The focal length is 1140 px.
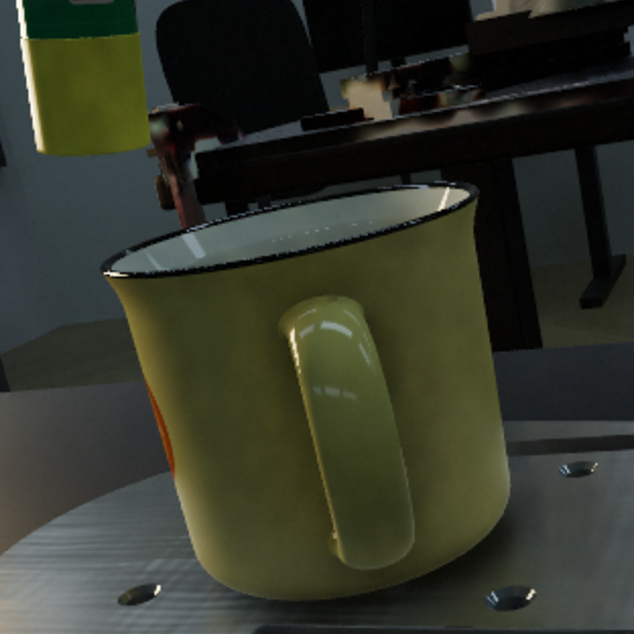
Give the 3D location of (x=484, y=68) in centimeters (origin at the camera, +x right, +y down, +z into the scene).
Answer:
(11.8, -17.5, 80.2)

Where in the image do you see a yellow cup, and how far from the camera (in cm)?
[393, 472], 22.2 cm

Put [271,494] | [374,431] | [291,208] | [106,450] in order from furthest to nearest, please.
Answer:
[106,450]
[291,208]
[271,494]
[374,431]

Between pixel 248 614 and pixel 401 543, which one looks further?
pixel 248 614

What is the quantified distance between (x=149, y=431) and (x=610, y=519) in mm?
287

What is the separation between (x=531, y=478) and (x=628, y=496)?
0.034 meters

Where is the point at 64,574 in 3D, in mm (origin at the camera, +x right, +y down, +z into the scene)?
(-72, 73, 328)

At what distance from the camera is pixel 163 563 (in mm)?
319

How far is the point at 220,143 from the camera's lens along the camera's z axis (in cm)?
80.8

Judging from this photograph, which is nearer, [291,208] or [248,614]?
[248,614]

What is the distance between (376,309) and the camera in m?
0.252

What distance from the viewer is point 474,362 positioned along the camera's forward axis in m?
0.272

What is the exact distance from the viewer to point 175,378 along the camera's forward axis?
10.47 inches

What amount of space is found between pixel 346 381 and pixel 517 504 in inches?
4.12

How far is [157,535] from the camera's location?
34.1 centimetres

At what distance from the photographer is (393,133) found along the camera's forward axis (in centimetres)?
70.8

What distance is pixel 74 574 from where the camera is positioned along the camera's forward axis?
32.6 cm

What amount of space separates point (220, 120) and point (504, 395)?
1.349ft
